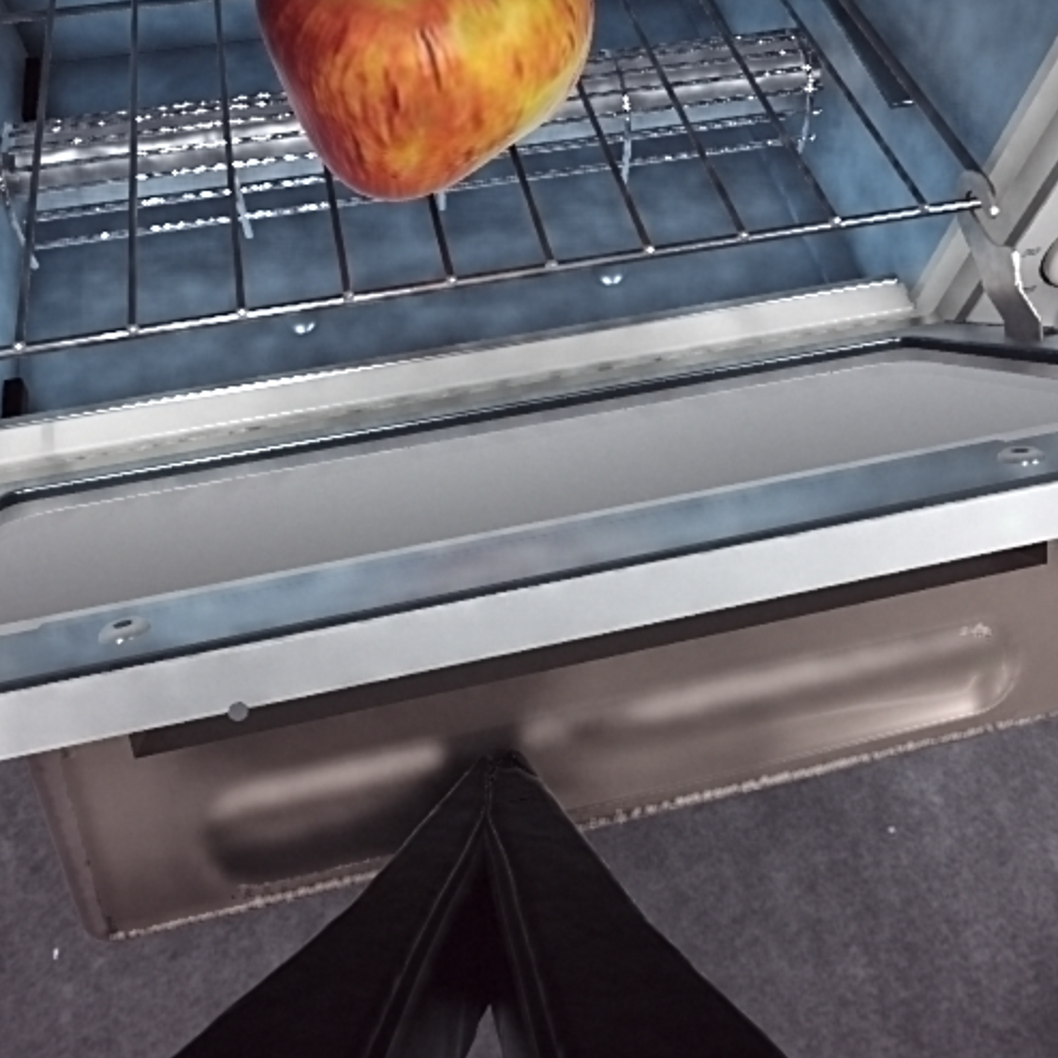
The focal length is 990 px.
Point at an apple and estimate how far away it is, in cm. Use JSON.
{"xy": [464, 28], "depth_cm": 18.7}
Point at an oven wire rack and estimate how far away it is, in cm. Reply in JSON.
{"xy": [923, 209], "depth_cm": 23.3}
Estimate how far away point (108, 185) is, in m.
0.286
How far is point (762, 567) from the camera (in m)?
0.118
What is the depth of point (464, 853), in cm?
9.4
